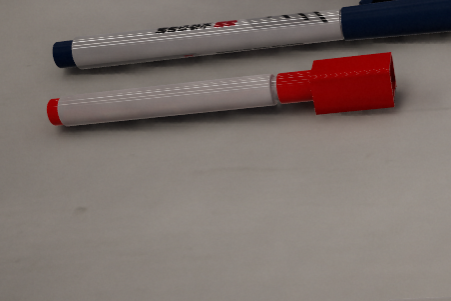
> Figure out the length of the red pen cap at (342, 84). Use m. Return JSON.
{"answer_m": 0.035}
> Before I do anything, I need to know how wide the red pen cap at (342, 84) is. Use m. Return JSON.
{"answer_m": 0.016}
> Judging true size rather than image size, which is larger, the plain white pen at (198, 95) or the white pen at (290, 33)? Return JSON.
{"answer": "white pen"}
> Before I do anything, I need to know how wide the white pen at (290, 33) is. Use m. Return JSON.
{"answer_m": 0.010}
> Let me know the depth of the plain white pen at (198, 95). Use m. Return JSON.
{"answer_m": 0.259}
